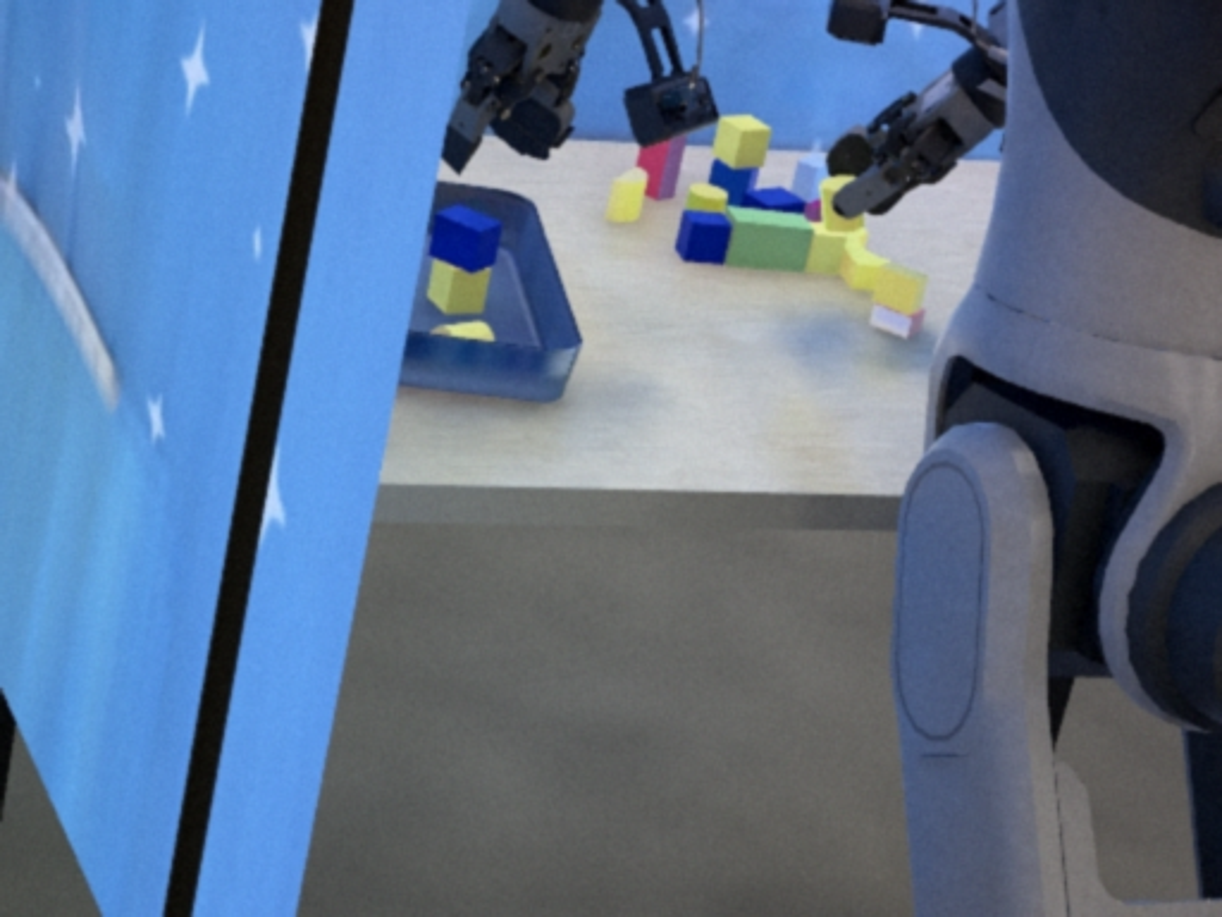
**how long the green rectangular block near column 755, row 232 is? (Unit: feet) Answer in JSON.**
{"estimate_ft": 0.2}

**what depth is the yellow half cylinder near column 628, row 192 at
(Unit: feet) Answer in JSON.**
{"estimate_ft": 8.4}

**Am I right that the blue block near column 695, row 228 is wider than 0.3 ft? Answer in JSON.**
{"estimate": false}

